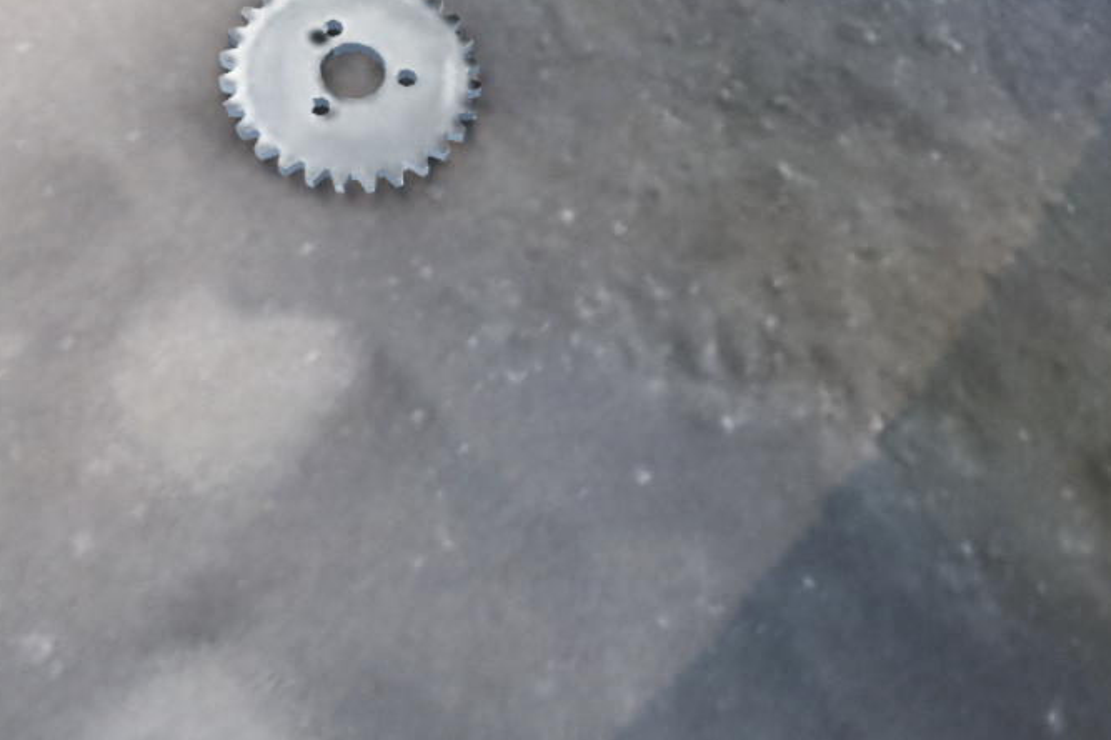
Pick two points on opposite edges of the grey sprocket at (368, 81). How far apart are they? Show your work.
Actual size ≈ 6.1 cm
Edges: (221, 52), (471, 102)
Size in pixels = √((471 − 221)² + (102 − 52)²) = 255 px
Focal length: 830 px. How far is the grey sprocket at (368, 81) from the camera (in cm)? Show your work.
Depth = focal length × actual size ÷ size in pixels = 830 × 6.1 ÷ 255 = 19.9 cm
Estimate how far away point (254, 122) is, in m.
0.197
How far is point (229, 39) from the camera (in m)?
0.205
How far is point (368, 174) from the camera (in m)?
0.197
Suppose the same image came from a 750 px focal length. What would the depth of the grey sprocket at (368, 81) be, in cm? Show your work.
Depth = focal length × actual size ÷ size in pixels = 750 × 6.1 ÷ 255 = 17.9 cm
